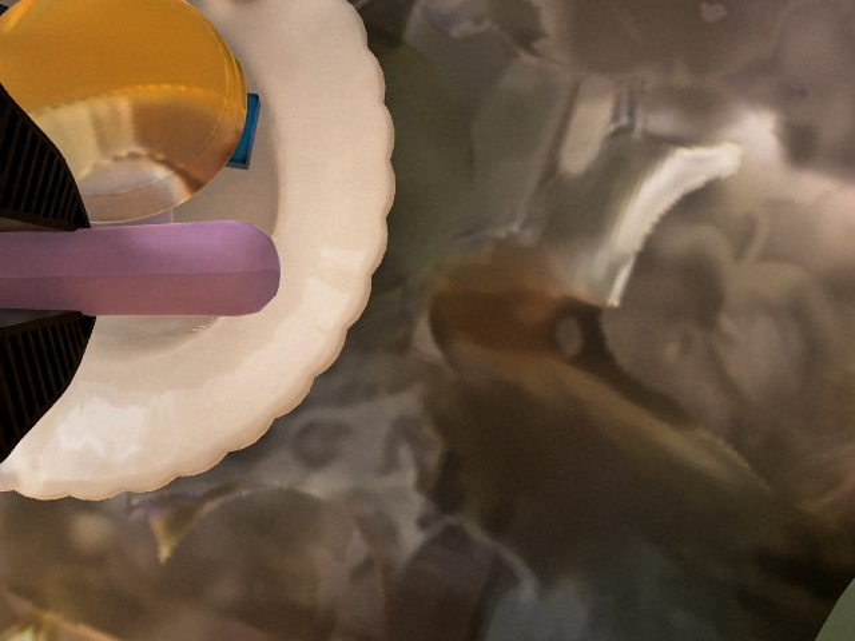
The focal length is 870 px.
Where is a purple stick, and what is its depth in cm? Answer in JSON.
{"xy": [226, 258], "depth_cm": 16.1}
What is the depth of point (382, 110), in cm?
19.7
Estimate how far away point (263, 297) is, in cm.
16.6
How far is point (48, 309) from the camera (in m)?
0.17
